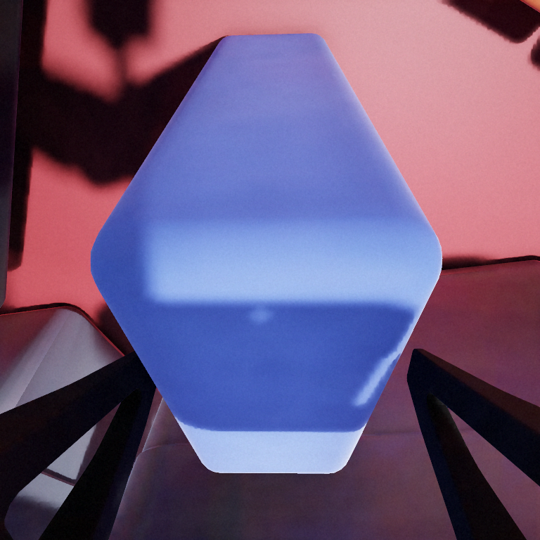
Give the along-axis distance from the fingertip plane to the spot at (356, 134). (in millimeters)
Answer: 11 millimeters
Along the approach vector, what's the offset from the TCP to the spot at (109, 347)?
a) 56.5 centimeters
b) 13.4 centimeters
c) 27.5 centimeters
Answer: c
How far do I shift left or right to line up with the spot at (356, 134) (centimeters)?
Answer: right 2.0 centimeters
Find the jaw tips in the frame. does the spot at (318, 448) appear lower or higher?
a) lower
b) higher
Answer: a
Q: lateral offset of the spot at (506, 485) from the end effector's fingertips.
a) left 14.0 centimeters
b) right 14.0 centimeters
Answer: b
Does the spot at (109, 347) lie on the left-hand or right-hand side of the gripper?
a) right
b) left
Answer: b
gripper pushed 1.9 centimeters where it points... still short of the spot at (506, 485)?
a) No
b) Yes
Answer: b
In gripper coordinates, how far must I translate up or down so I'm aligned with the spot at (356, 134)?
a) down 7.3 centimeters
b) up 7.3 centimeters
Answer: b
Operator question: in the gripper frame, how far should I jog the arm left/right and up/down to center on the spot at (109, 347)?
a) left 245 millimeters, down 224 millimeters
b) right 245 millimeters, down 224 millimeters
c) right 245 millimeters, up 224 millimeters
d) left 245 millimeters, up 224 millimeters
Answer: a
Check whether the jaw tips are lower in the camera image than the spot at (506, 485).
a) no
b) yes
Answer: a
